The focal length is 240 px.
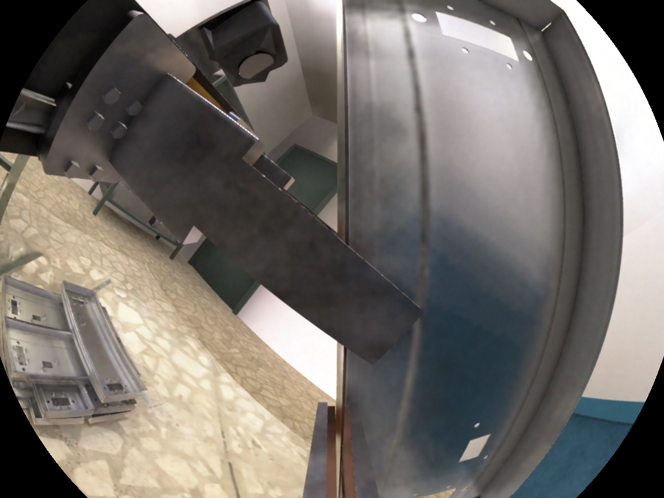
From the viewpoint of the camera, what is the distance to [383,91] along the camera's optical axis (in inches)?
2.91

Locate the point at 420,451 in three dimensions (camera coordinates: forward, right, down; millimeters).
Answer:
(92, 48, 110)

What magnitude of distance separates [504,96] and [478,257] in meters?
0.07

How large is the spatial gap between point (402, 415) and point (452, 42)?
0.17 metres

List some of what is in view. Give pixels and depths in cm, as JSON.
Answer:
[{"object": "steel channel", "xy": [96, 343], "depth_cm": 36.5}]

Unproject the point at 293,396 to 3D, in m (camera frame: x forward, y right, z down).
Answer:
(1.400, -0.261, 0.996)

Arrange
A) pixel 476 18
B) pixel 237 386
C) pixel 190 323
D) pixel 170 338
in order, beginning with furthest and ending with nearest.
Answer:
1. pixel 190 323
2. pixel 237 386
3. pixel 170 338
4. pixel 476 18

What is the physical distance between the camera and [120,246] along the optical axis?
48.56 inches

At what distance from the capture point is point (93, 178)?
35 millimetres

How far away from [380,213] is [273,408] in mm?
1368

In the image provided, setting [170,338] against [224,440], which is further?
[170,338]

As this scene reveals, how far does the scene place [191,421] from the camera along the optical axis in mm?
572

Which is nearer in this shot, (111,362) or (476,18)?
(476,18)

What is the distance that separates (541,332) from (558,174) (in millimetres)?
79

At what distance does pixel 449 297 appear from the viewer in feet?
0.27

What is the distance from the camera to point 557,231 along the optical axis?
7.9 cm

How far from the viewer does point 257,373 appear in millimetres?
1363

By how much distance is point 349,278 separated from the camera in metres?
0.04
